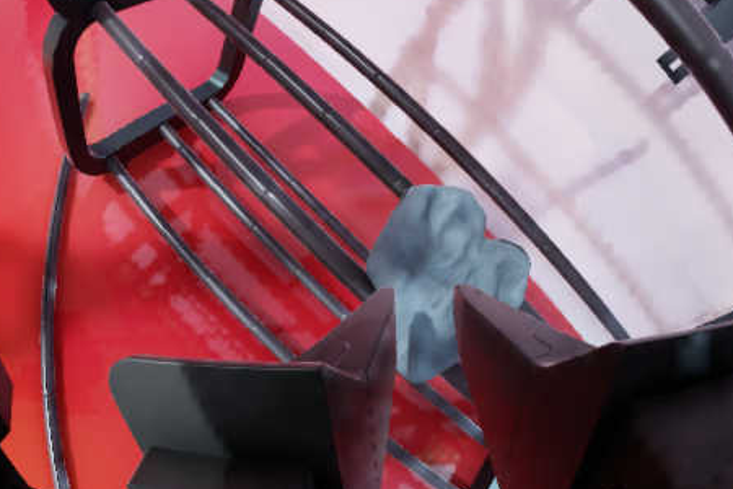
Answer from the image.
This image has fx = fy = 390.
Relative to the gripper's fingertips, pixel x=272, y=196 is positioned fifty-seven millimetres left, twenty-one millimetres up and fifty-two millimetres forward.
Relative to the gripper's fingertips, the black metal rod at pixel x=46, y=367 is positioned two hundred forty-eight millimetres left, eighty-eight millimetres down and fifty-one millimetres forward.
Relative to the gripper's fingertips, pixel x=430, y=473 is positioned twenty-two millimetres right, two hundred eleven millimetres down and ninety-eight millimetres forward.
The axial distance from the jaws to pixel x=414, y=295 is thirty-five millimetres.
